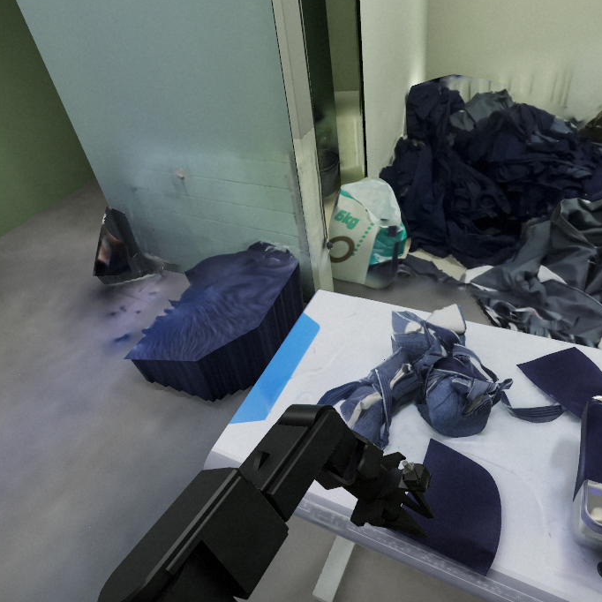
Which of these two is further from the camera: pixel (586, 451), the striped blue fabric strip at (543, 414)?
That would be the striped blue fabric strip at (543, 414).
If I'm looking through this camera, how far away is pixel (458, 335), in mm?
Maybe 910 mm.
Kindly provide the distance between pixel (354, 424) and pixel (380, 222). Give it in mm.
Roughly 1636 mm in a straight line.
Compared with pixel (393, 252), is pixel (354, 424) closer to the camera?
Yes
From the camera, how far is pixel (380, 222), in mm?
I'd estimate 2296 mm.
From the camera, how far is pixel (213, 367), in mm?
Somewhere near 1795 mm.
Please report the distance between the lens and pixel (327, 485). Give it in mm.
About 634 mm.
